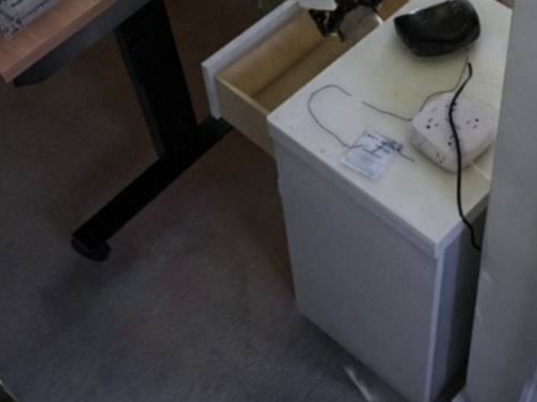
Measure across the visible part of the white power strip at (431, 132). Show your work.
True size ≈ 6.7 cm
Endpoints: (410, 134), (452, 132)
Apparent size = √((452 − 410)² + (134 − 132)²) = 42 px
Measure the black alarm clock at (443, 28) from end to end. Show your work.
True size ≈ 13.4 cm
Endpoints: (402, 42), (478, 17)
Apparent size = √((478 − 402)² + (42 − 17)²) = 80 px
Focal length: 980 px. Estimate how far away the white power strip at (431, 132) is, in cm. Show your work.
Depth = focal length × true size / apparent size = 980 × 6.7 / 42 = 156.3 cm
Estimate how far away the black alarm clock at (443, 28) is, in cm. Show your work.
Depth = focal length × true size / apparent size = 980 × 13.4 / 80 = 164.2 cm
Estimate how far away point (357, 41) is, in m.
1.814
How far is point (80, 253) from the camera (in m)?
2.171
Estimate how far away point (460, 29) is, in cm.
163.1
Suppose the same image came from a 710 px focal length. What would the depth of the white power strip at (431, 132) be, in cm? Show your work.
Depth = focal length × true size / apparent size = 710 × 6.7 / 42 = 113.3 cm
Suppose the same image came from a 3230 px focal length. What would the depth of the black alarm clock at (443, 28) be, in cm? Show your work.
Depth = focal length × true size / apparent size = 3230 × 13.4 / 80 = 541.0 cm
